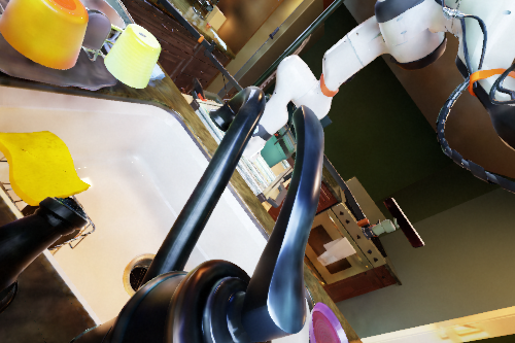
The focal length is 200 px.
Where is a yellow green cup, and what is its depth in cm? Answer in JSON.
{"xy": [128, 56], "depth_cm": 35.1}
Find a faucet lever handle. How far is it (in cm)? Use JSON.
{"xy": [281, 308], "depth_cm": 6.2}
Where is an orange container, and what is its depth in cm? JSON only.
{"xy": [45, 23], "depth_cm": 24.1}
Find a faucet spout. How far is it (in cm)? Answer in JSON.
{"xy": [172, 258], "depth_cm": 13.2}
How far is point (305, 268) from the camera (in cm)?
64.8
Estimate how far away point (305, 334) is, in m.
0.515
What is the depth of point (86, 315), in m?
0.214
